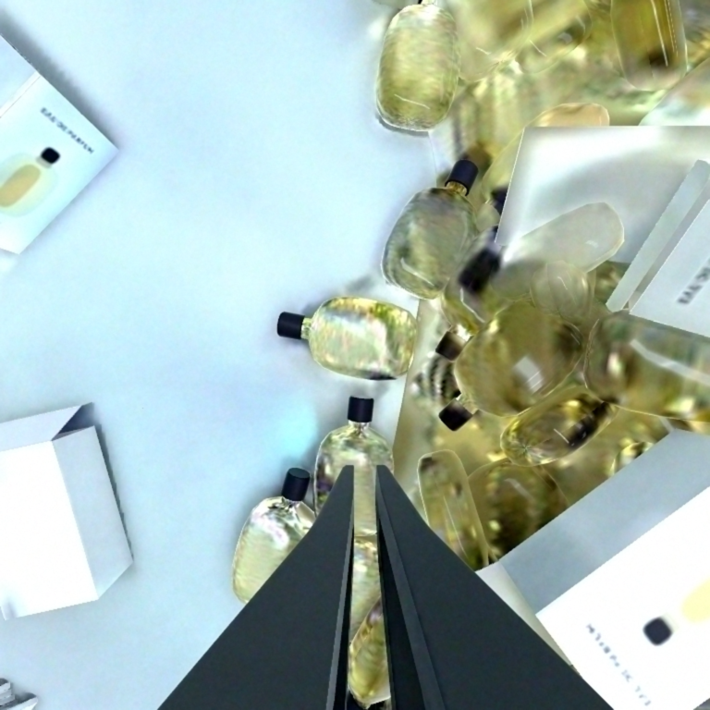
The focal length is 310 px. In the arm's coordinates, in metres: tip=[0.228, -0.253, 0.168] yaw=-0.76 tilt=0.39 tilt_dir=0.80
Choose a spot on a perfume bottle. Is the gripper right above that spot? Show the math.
Perfume bottle: pixel (416, 32)
Where the gripper would land: (359, 422)
Offset right in the image ≈ 0.030 m
Offset up in the image ≈ 0.214 m
Image right, in the arm's axes = (cos(yaw), sin(yaw)) = (cos(-0.76), sin(-0.76)) = (0.725, -0.689)
Image up, in the arm's axes = (-sin(yaw), cos(yaw)) = (0.689, 0.725)
Move = offset right × image right + offset up × image up = 0.030 × (0.725, -0.689) + 0.214 × (0.689, 0.725) = (0.169, 0.134) m
New position = tip + move = (0.228, -0.253) + (0.169, 0.134) = (0.397, -0.119) m
Length of the move = √(0.169² + 0.134²) = 0.216 m
Lined up (within 0.02 m)? 0.216 ≥ 0.02, so no
